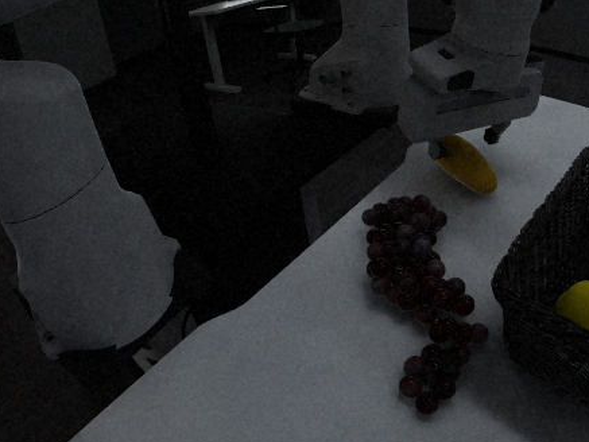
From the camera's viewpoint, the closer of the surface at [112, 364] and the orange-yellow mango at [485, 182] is the surface at [112, 364].
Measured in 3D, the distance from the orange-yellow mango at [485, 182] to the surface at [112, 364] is 46 centimeters.
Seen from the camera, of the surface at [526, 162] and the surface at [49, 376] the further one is the surface at [49, 376].
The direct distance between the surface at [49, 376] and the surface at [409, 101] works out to 152 centimeters.
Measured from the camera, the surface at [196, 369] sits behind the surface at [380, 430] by 7 centimeters.
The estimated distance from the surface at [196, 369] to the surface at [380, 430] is 17 centimeters.
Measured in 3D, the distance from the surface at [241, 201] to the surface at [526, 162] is 42 centimeters.
